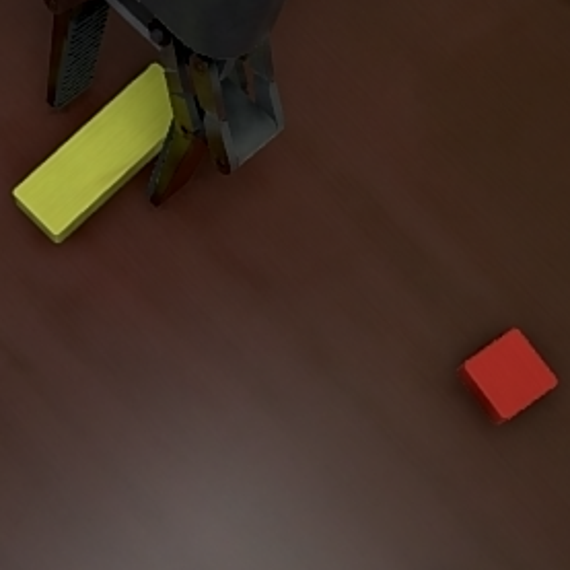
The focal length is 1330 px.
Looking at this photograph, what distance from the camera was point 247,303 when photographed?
0.59 metres

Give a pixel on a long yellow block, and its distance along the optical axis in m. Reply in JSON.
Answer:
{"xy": [108, 134], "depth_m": 0.589}

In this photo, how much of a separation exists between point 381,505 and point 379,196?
0.14 m

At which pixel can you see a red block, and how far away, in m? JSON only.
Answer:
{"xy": [525, 379], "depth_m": 0.577}

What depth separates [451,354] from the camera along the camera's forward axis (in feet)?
1.94

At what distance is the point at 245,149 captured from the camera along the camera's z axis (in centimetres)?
50.8

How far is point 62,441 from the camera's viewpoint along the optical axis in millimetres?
564

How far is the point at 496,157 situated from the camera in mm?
619

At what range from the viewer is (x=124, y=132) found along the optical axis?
590mm

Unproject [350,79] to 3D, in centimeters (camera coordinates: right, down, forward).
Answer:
(2.9, -9.4, 62.2)

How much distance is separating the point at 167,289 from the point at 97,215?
0.05 metres

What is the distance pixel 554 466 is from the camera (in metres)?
0.58

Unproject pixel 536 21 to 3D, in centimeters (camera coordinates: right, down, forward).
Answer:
(11.5, -12.1, 63.9)

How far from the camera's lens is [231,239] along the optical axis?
59.6 cm

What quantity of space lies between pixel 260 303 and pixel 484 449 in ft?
0.38

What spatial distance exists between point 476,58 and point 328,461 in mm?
200

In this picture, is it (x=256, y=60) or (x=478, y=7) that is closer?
(x=256, y=60)

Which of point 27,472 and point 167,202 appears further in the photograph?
point 167,202
